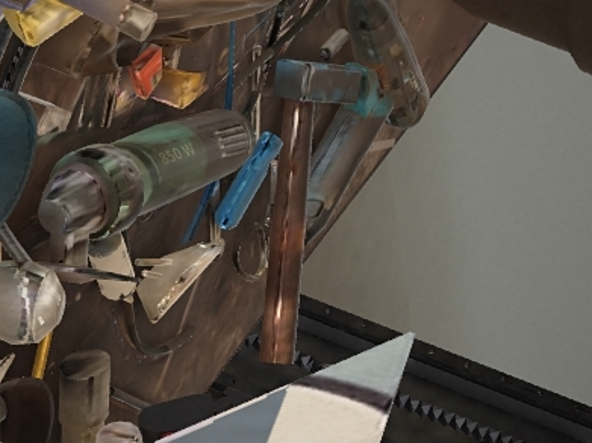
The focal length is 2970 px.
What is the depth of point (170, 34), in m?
2.121
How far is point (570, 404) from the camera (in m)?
2.866
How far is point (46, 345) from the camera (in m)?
2.183
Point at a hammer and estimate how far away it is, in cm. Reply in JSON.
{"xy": [283, 294], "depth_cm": 238.8}
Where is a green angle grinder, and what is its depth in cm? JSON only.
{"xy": [214, 144], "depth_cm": 222.5}
